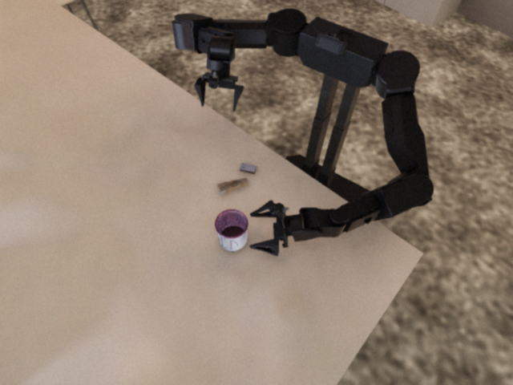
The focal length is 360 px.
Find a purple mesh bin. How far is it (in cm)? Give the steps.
Position in the image: (234, 227)
Endpoints: (231, 209), (231, 251)
Apparent span = 251 − 209 = 42 px
Physical span ≈ 11.9 cm
Distance = focal length × physical span ÷ apparent span = 360 × 11.9 ÷ 42 = 102.0 cm
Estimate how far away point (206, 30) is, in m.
1.14
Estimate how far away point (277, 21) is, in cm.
119.4
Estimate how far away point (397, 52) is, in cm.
107.5
